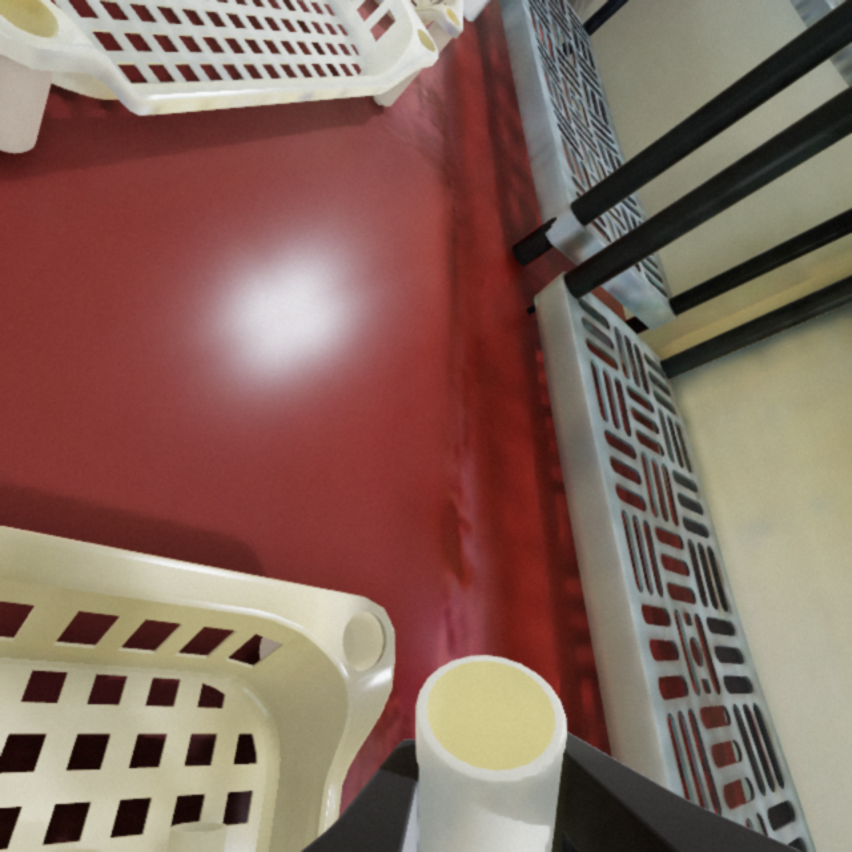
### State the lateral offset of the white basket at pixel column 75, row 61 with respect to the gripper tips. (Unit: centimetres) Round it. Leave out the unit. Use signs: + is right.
-12

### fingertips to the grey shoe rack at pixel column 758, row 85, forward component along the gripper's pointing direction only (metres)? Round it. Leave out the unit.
0.26

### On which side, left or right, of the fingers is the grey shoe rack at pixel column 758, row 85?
right

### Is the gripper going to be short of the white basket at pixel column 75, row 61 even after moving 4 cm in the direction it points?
Yes.

